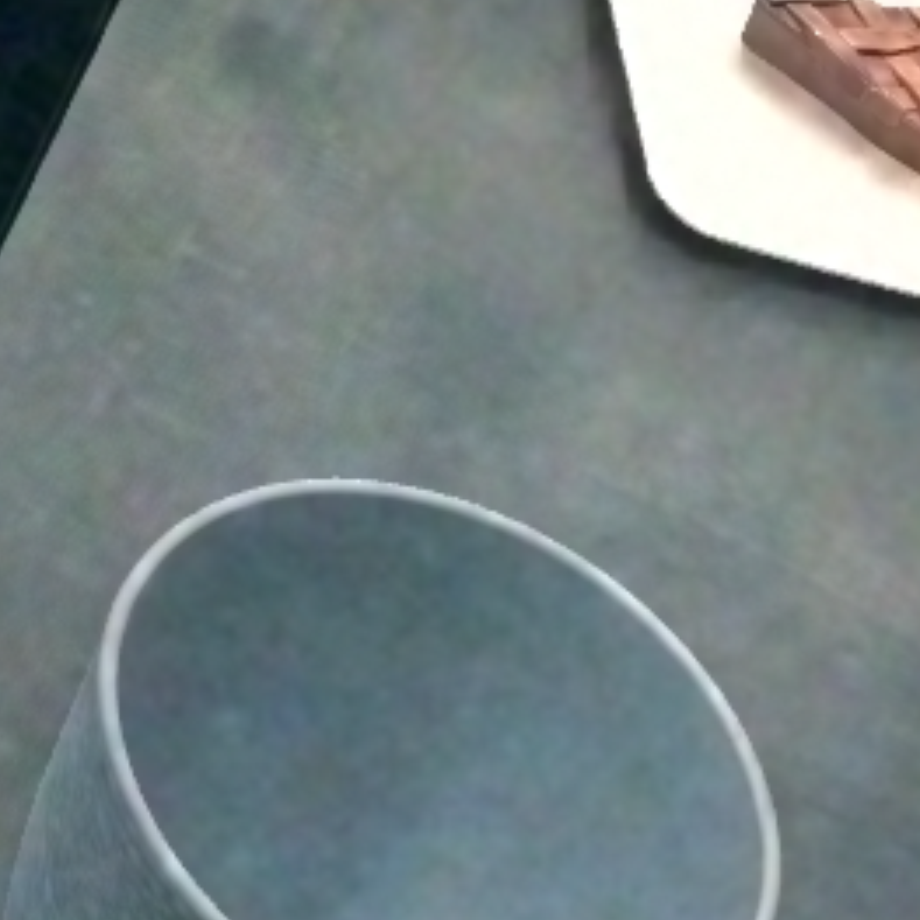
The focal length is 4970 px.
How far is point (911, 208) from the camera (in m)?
1.172
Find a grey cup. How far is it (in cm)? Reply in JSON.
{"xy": [446, 729], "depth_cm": 90.7}
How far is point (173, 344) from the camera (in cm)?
104.4
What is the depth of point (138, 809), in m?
0.800
